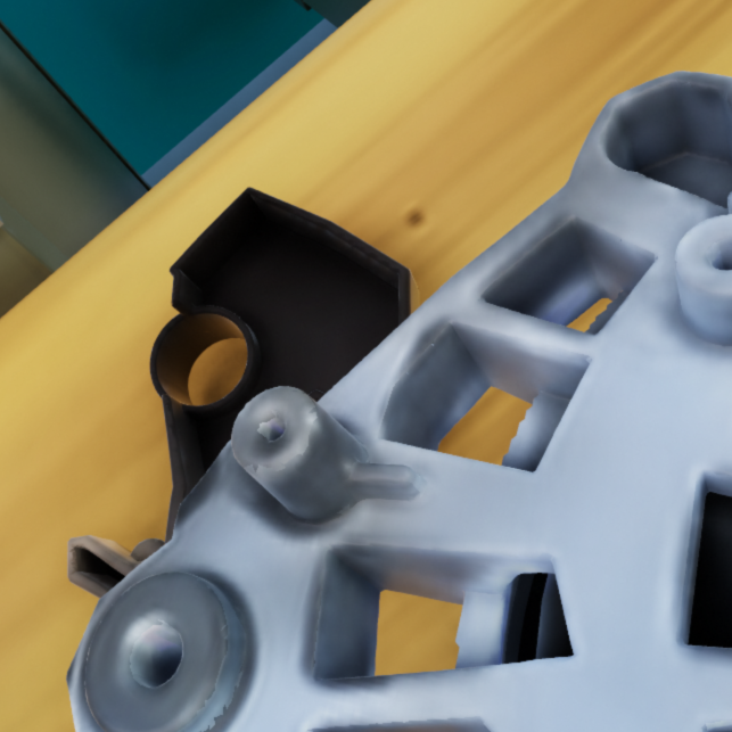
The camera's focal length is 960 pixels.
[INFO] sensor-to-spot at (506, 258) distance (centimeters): 11.2
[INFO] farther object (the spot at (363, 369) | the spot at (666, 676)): spot at (363, 369)
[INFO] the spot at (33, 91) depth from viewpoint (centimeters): 80.2
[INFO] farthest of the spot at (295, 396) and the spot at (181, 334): spot at (181, 334)
